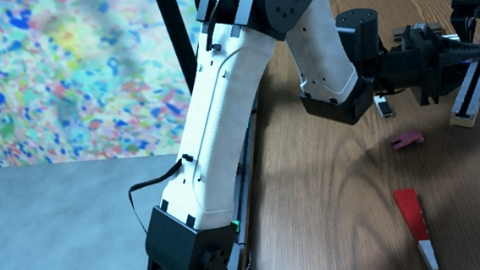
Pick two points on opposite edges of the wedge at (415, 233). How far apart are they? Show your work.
Real size ≈ 10.4 cm
Edge pixels: (402, 189), (424, 260)
Size in pixels = sqrt((424 - 402)^2 + (260 - 189)^2) = 74 px
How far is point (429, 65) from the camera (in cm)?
56.4
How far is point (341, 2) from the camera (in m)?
1.190
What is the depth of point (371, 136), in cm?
69.2
